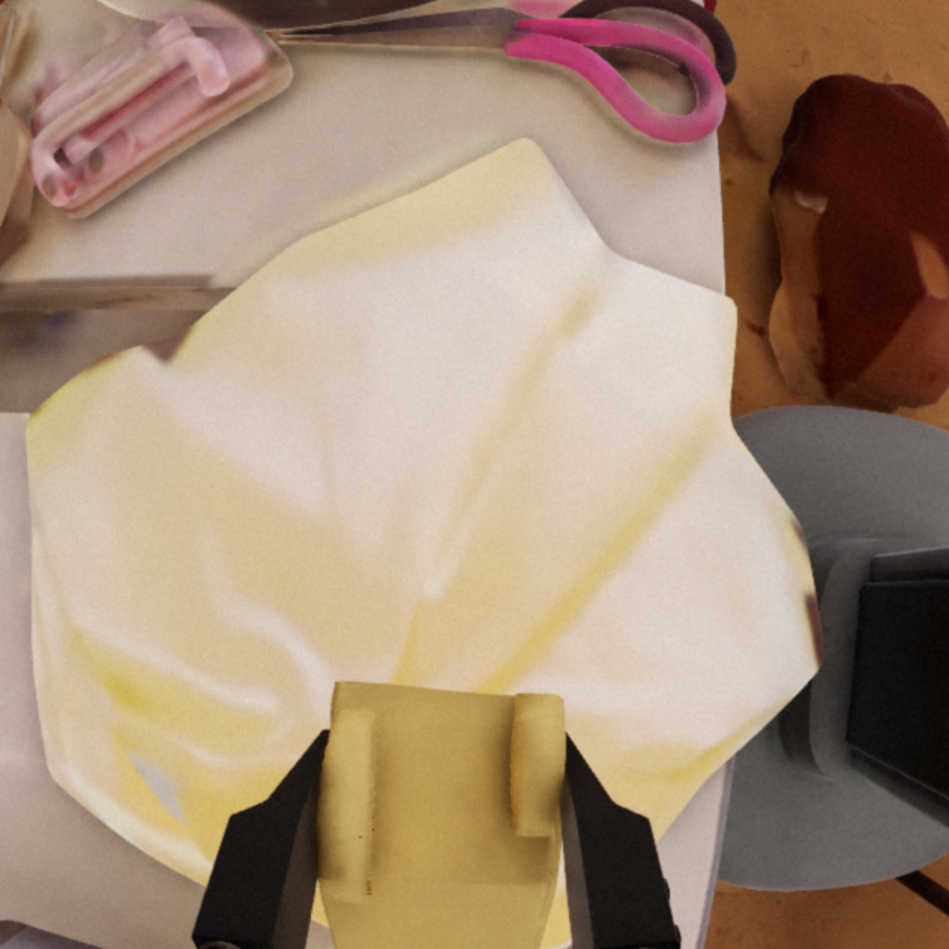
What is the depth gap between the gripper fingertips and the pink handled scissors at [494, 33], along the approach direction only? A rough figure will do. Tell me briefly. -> Estimated 8 inches.
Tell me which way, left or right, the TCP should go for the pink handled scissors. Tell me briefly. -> Right, as far as I can tell.
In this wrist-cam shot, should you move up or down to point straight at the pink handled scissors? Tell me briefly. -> Up.
